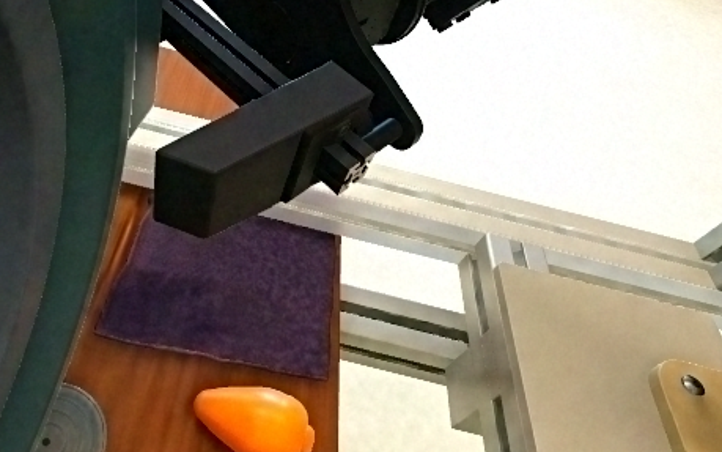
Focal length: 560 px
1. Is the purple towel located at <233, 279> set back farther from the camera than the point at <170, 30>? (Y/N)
Y
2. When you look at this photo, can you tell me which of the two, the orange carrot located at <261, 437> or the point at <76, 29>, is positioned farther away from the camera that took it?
orange carrot located at <261, 437>
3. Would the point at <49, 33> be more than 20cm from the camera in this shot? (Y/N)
N
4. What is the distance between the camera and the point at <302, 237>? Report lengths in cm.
36.0
